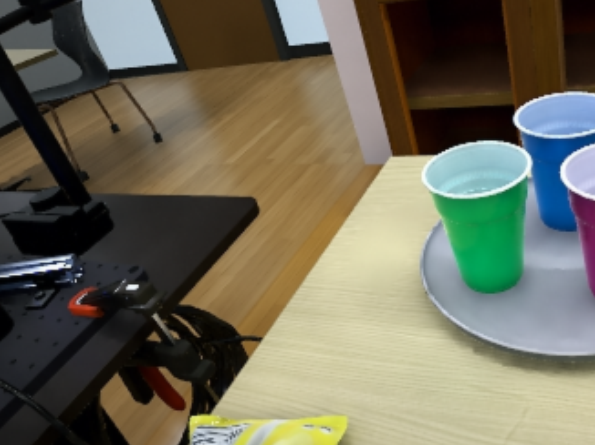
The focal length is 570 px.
The actual length of the green plastic cup at x=493, y=194 is close to 13.2 cm.
To grasp the green plastic cup at x=493, y=194, the gripper must open about 7.4 cm.
Seen from the camera, the green plastic cup at x=493, y=194 lies at a depth of 44.0 cm.
